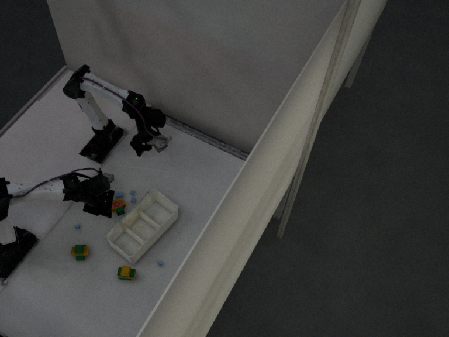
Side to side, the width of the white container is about sixteen centimetres.
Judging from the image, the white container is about twenty-nine centimetres long.
